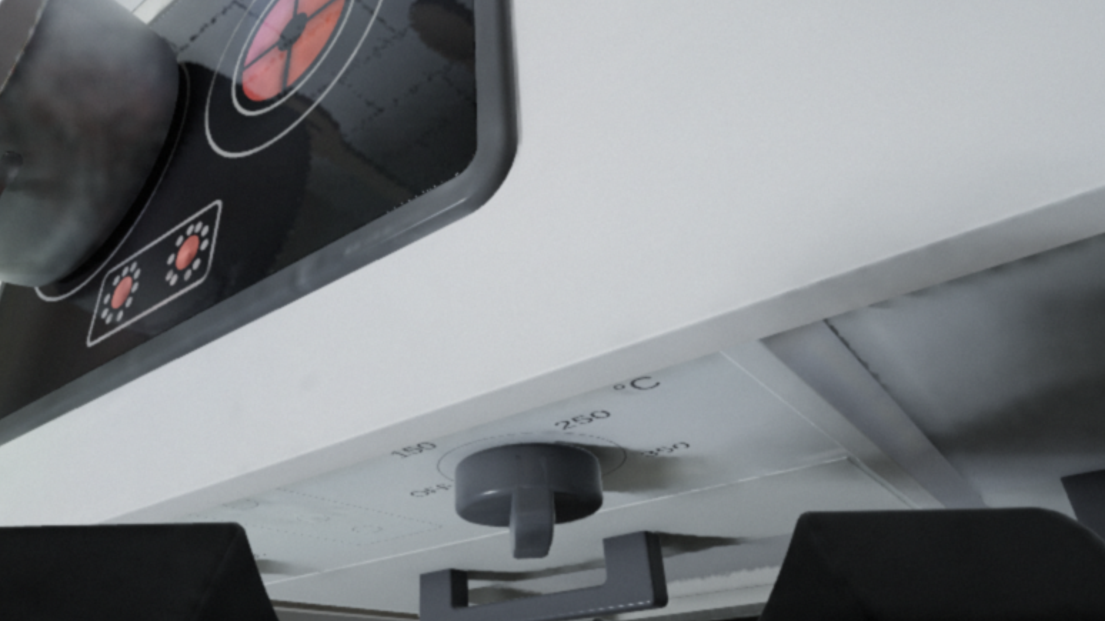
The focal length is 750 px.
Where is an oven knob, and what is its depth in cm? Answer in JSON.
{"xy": [553, 478], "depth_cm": 18.2}
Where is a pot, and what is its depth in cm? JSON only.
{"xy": [99, 103], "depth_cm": 24.0}
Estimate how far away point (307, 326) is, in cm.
17.8
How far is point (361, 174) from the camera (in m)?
0.181
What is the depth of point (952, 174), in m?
0.099
